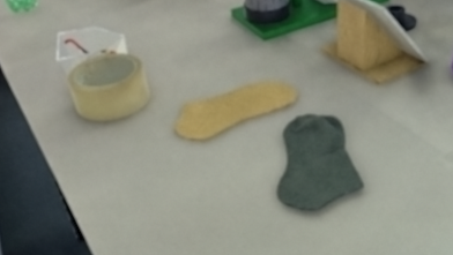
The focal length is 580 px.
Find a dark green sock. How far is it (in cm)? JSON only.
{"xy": [306, 142], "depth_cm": 70.6}
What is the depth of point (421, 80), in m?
0.80
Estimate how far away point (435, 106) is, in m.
0.75
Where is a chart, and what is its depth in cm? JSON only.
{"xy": [379, 39], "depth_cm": 81.1}
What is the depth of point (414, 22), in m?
0.93
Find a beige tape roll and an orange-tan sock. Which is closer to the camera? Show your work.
Beige tape roll: at (110, 76), depth ≈ 87.0 cm
Orange-tan sock: at (199, 125), depth ≈ 76.2 cm
Compare the depths: 76.2 < 87.0
Closer: orange-tan sock
